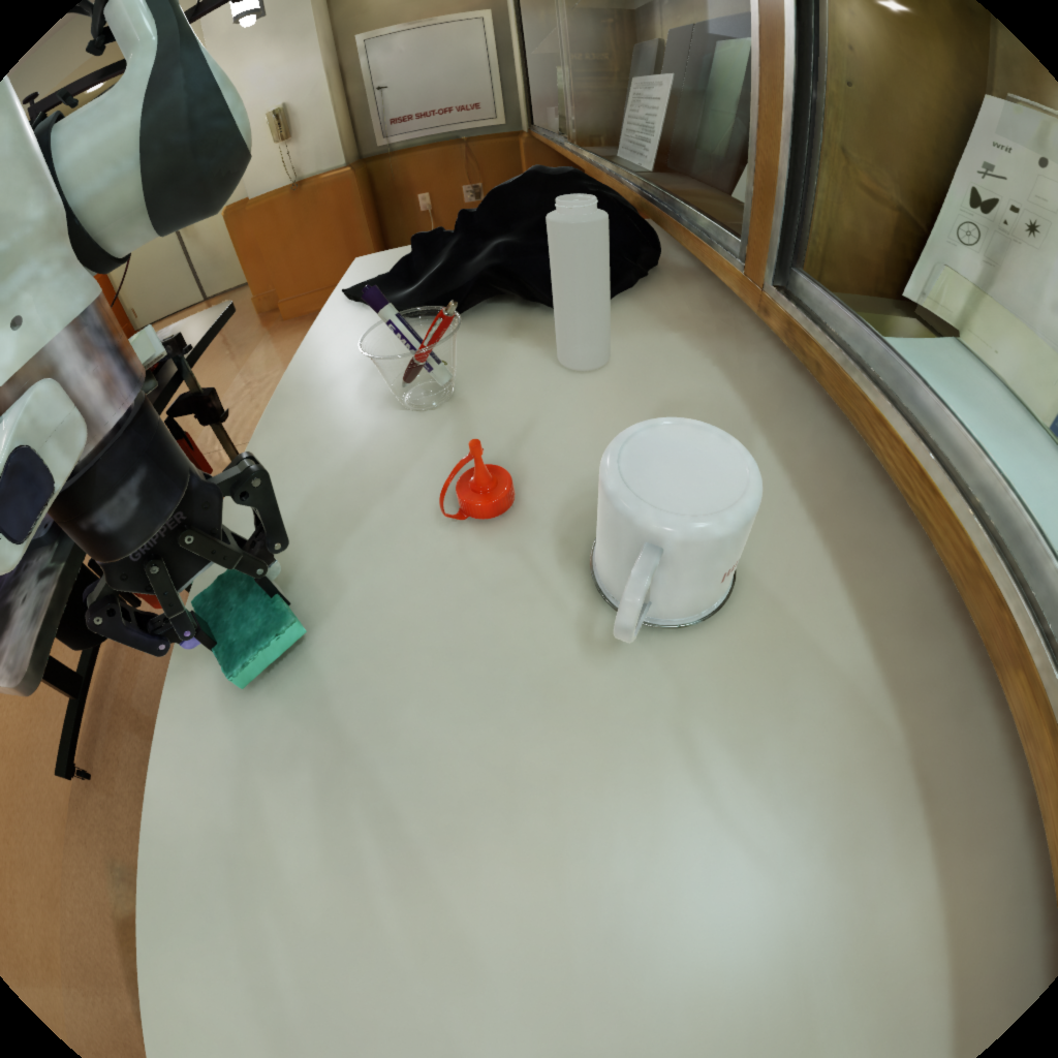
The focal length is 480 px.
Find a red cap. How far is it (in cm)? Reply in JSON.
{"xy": [475, 495], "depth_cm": 33.3}
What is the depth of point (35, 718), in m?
0.98
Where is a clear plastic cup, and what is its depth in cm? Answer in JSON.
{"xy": [411, 385], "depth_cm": 39.8}
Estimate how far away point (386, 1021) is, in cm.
14.1
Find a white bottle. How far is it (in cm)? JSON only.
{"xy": [589, 265], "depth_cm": 35.6}
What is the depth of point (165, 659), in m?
1.14
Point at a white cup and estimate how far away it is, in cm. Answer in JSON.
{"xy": [682, 494], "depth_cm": 22.1}
